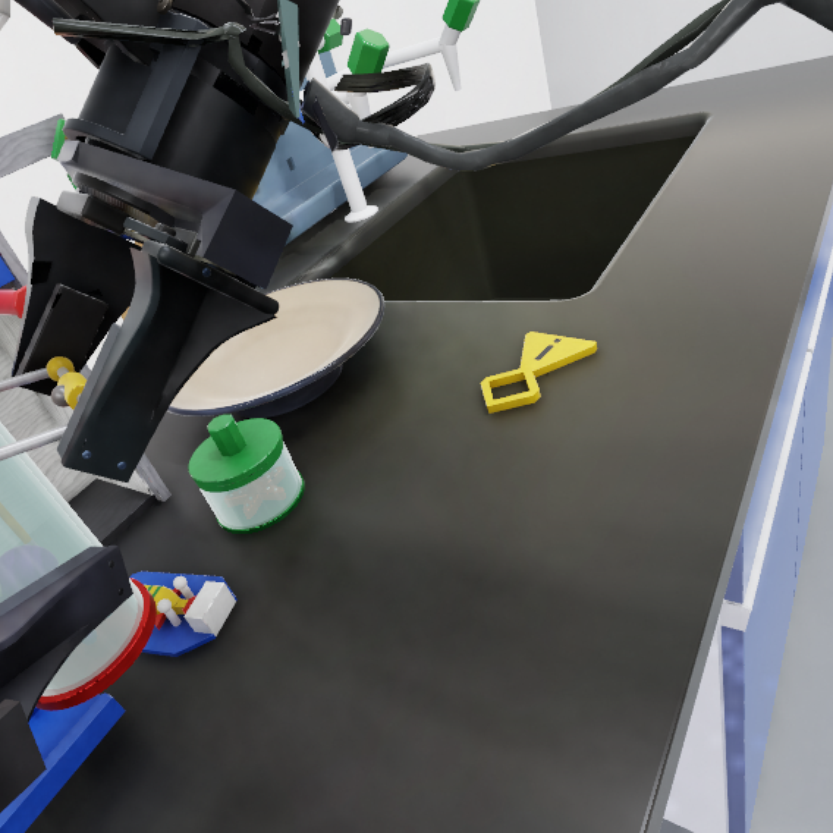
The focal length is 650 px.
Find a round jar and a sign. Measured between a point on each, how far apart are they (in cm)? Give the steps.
Round jar: pixel (274, 484), depth ≈ 43.6 cm
Sign: pixel (540, 360), depth ≈ 49.5 cm
Offset across the image ≈ 21.3 cm
Depth offset = 49.5 - 43.6 = 5.9 cm
Distance = sqrt(offset across the image^2 + depth offset^2) = sqrt(21.3^2 + 5.9^2) = 22.1 cm
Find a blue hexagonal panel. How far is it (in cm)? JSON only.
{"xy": [207, 599], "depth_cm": 37.8}
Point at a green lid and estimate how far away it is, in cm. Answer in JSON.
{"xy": [214, 455], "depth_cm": 44.7}
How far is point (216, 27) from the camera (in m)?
0.202
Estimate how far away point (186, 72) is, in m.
0.194
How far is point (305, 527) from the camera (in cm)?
43.3
